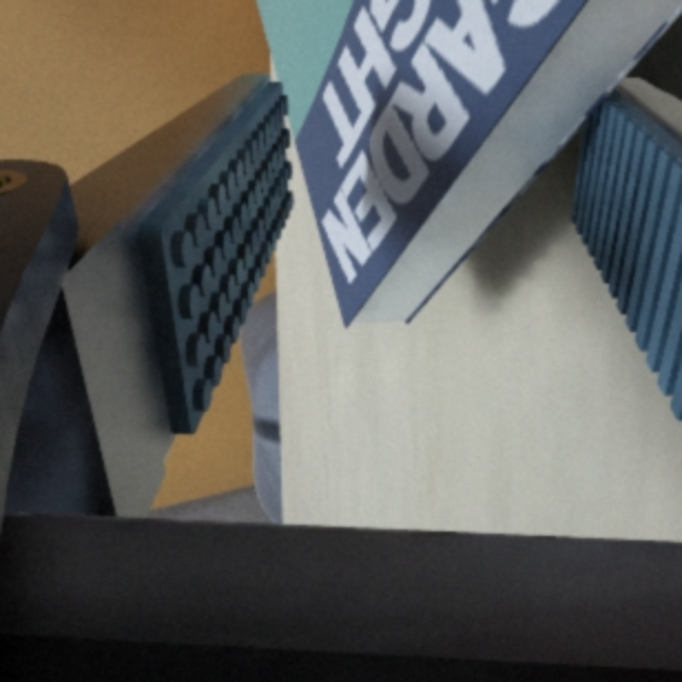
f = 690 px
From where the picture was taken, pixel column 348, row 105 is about 132 mm away.
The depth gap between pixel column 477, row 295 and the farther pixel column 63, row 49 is 563 mm.
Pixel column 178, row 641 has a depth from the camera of 25 mm.
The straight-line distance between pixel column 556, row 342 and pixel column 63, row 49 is 744 mm.
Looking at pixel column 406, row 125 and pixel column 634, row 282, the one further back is pixel column 406, row 125.
